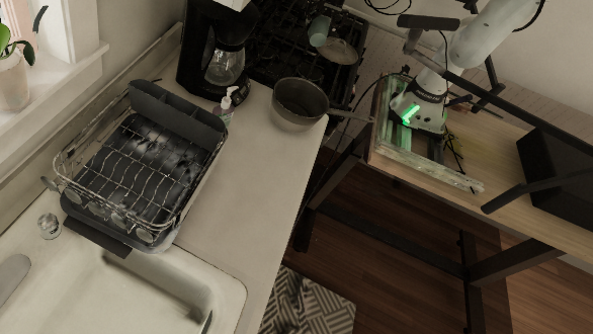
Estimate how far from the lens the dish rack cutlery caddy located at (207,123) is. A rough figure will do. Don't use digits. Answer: Ninety-two centimetres.
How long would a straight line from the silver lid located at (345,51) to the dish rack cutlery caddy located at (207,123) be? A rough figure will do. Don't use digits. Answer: Eighty-three centimetres.
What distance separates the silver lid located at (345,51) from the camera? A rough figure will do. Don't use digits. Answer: One hundred fifty-two centimetres.
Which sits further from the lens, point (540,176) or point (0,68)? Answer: Point (540,176).
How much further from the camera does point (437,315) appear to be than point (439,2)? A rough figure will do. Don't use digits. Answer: Thirty-five centimetres.
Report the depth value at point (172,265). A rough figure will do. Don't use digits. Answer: Seventy-seven centimetres.
